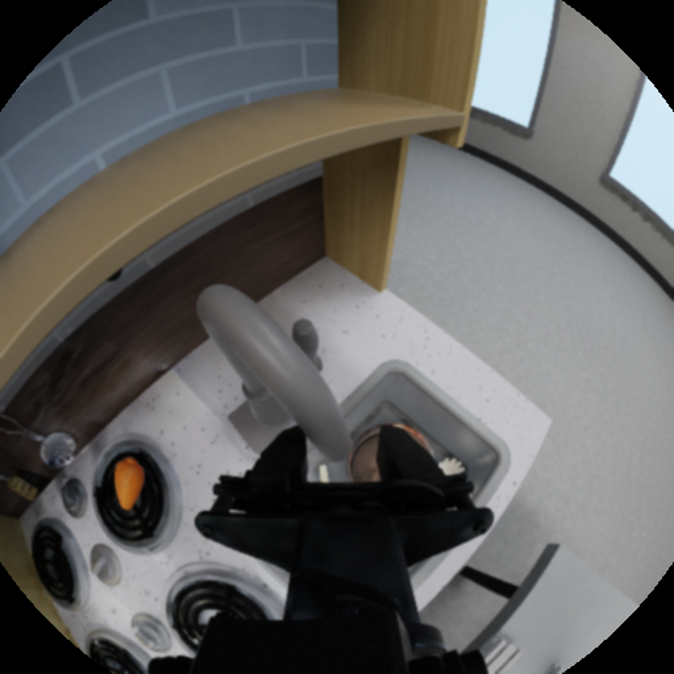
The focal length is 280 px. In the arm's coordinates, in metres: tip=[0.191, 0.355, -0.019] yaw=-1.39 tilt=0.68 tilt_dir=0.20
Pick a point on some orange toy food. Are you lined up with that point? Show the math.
Orange toy food: pixel (124, 473)
Going straight down, the gripper lands at: (343, 448)
Offset right in the picture ≈ -0.204 m
Offset up in the picture ≈ -0.034 m
Picture right, in the arm's axes = (cos(yaw), sin(yaw)) = (cos(-1.39), sin(-1.39)) = (0.180, -0.984)
Picture up, in the arm's axes = (-sin(yaw), cos(yaw)) = (0.984, 0.180)
Move = offset right × picture right + offset up × picture up = -0.204 × (0.180, -0.984) + (-0.034) × (0.984, 0.180) = (-0.070, 0.195) m
Goal = tip + move = (0.191, 0.355) + (-0.070, 0.195) = (0.121, 0.550) m
Length of the move = √((-0.070)² + 0.195²) = 0.207 m
Lined up (within 0.02 m)? 0.207 ≥ 0.02, so no
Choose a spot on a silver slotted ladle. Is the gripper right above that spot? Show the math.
Silver slotted ladle: pixel (71, 441)
Going straight down, the gripper lands at: (343, 448)
Offset right in the picture ≈ -0.317 m
Offset up in the picture ≈ -0.020 m (measured parallel to the ground, though from here the point appears above the landing spot)
Picture right, in the arm's axes = (cos(yaw), sin(yaw)) = (cos(-1.39), sin(-1.39)) = (0.180, -0.984)
Picture up, in the arm's axes = (-sin(yaw), cos(yaw)) = (0.984, 0.180)
Move = offset right × picture right + offset up × picture up = -0.317 × (0.180, -0.984) + (-0.020) × (0.984, 0.180) = (-0.077, 0.308) m
Goal = tip + move = (0.191, 0.355) + (-0.077, 0.308) = (0.114, 0.663) m
Length of the move = √((-0.077)² + 0.308²) = 0.317 m
Lined up (within 0.02 m)? 0.317 ≥ 0.02, so no
